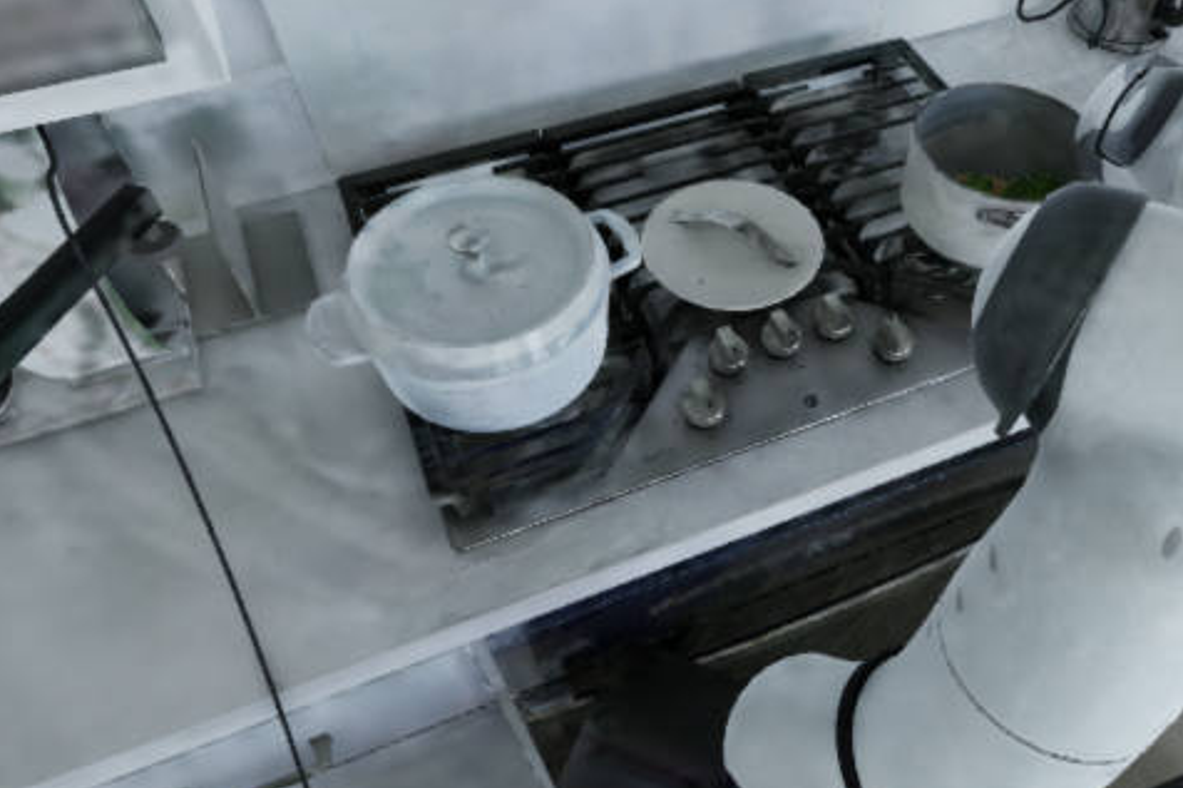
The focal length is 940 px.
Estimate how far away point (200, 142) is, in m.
1.050
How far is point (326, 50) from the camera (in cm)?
103.0
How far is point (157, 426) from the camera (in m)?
0.948
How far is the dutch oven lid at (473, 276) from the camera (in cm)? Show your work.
Physical size ≈ 23.3 cm
Edge pixels: (340, 291), (608, 262)
Apparent size = √((608 - 340)² + (291 - 262)²) = 270 px
Distance = focal length · physical size / apparent size = 940 · 23.3 / 270 = 81.1 cm
